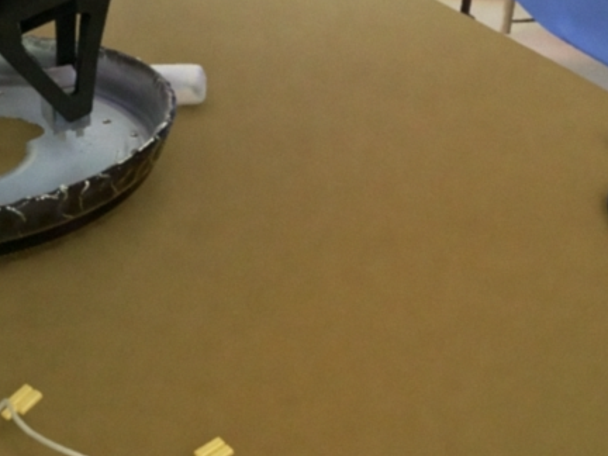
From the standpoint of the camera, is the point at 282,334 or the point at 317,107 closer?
the point at 282,334

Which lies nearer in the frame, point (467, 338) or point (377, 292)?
point (467, 338)

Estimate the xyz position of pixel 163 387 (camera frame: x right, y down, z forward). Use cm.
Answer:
(-4.8, 5.5, 22.3)

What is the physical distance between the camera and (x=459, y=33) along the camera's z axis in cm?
65.0

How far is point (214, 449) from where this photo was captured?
19.5 centimetres

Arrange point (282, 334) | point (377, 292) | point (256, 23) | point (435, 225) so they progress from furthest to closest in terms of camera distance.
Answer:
point (256, 23) > point (435, 225) > point (377, 292) > point (282, 334)

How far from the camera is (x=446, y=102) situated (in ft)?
1.56

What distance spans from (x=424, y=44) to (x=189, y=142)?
30.6 cm

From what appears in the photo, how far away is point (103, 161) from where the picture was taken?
0.35m

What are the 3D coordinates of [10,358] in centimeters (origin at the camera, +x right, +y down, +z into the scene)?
(-10.5, 4.9, 22.5)

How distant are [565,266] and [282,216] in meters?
0.14

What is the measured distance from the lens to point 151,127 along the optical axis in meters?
0.39

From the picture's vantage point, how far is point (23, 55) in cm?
28.9

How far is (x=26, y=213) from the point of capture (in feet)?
0.83

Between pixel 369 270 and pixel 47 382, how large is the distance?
14.2 centimetres

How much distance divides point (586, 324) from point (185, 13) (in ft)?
1.63

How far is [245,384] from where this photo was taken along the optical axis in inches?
8.99
